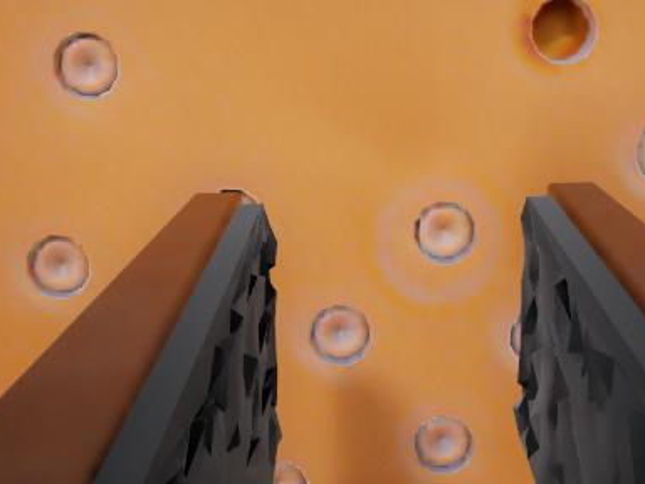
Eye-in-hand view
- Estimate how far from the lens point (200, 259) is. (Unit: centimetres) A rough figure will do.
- 7 centimetres.
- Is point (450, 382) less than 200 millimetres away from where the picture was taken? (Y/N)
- Y.
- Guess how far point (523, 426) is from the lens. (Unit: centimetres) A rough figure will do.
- 9 centimetres.
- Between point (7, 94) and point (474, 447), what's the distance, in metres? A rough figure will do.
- 0.07 metres.
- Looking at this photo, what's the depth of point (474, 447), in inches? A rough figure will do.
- 5 inches.
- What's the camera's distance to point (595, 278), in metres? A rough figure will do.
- 0.06 metres.
